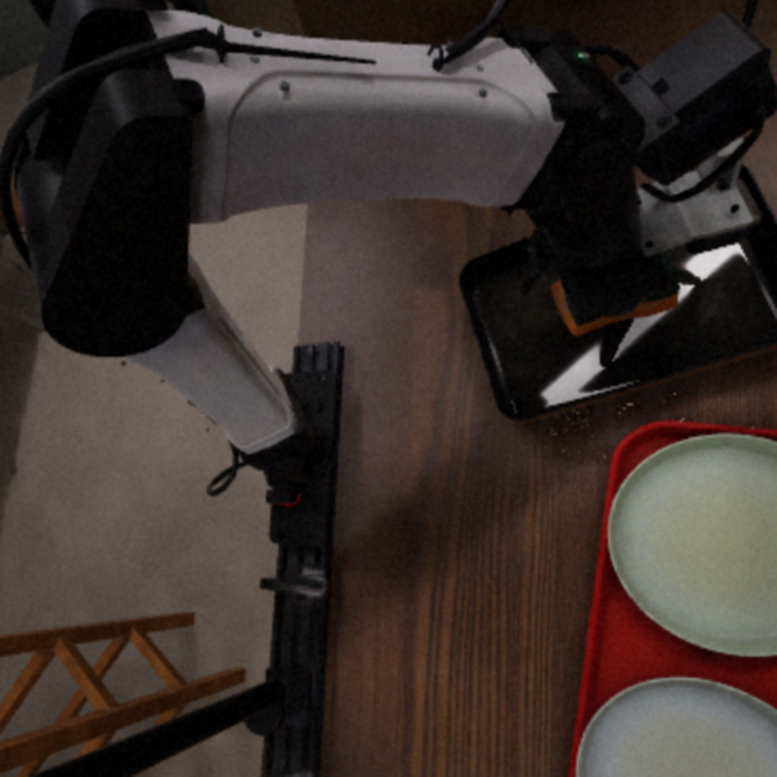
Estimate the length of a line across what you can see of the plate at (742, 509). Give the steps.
True size ≈ 18.5 cm
Opposite edges: (738, 435), (738, 656)
Size in pixels = 656 - 435 = 221 px
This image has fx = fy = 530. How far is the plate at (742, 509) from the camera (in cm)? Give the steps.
Distance from the camera = focal length · true size / size in pixels = 530 · 18.5 / 221 = 44.4 cm
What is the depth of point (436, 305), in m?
0.619
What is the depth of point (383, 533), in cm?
59.1
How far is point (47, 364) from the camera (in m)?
1.954
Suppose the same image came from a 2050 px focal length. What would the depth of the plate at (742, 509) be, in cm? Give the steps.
Distance from the camera = focal length · true size / size in pixels = 2050 · 18.5 / 221 = 171.6 cm
